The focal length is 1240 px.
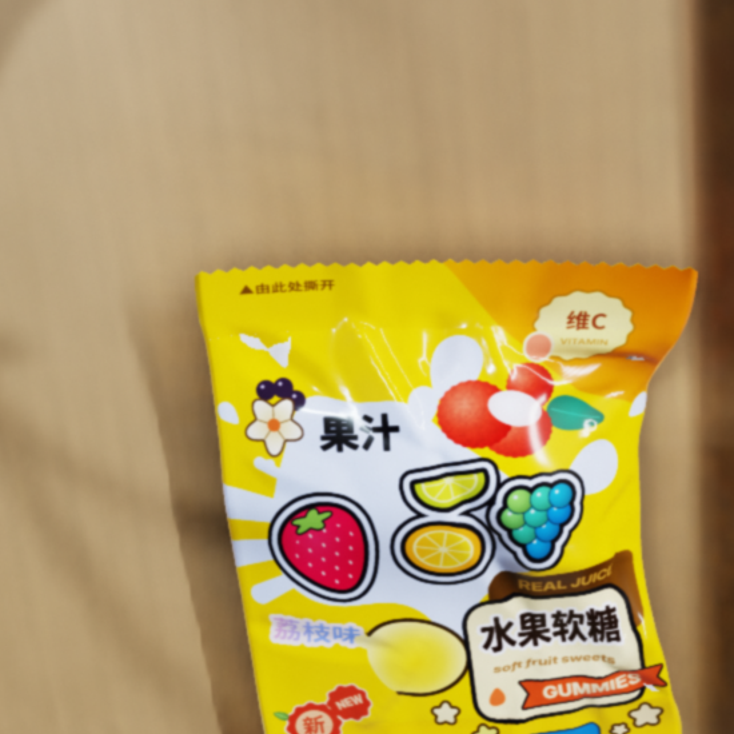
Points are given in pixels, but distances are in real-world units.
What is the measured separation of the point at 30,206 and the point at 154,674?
0.327ft

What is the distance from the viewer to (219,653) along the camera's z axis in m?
0.260

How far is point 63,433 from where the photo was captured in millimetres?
251

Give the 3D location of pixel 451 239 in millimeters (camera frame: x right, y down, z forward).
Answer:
(16, -24, 240)

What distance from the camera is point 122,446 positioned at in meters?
0.252

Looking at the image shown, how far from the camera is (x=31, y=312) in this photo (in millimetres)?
246

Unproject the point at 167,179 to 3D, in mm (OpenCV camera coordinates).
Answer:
(-38, -35, 240)

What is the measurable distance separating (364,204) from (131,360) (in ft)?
0.182

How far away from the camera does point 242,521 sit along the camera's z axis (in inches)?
9.47

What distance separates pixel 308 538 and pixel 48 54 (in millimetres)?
102

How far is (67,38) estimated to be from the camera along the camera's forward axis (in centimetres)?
23.5

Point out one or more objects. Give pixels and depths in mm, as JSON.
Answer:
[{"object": "yellow sachet", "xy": [431, 491], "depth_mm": 229}]

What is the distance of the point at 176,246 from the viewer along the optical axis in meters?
0.243

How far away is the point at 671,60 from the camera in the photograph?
23.2 centimetres

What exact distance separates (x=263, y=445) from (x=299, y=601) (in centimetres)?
3.2
